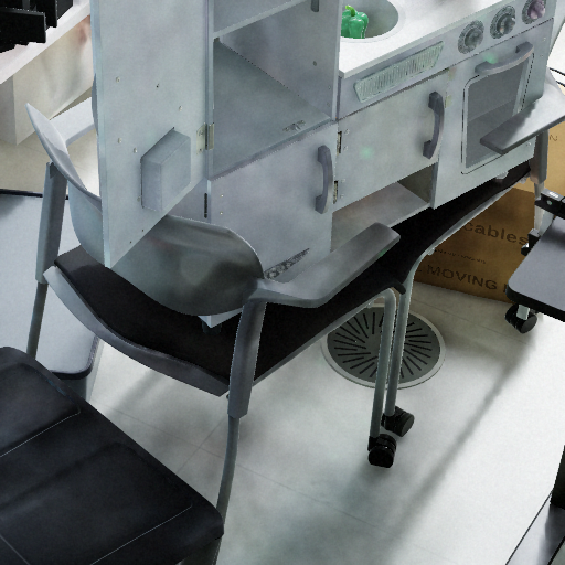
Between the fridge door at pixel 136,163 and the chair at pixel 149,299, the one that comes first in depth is the fridge door.
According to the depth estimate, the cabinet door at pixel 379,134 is 9.0 ft from the camera.
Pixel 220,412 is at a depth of 10.7 ft.
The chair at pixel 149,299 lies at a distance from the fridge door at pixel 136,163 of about 1.8 ft.
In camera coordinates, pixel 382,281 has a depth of 9.5 ft.
